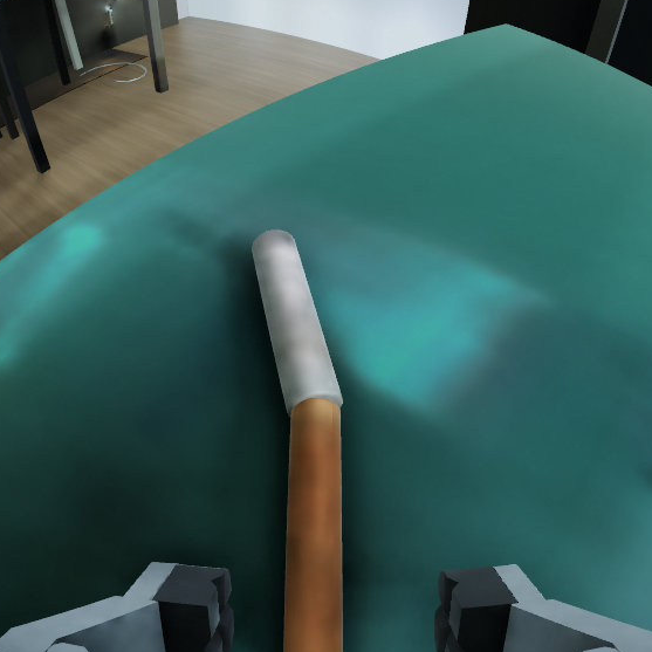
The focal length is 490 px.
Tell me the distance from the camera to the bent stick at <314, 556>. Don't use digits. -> Ninety millimetres.
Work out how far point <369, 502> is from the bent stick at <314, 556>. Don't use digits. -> Twenty-four millimetres.
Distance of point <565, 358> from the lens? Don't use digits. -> One hundred forty millimetres.
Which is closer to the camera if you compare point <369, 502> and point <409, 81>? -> Point <369, 502>.
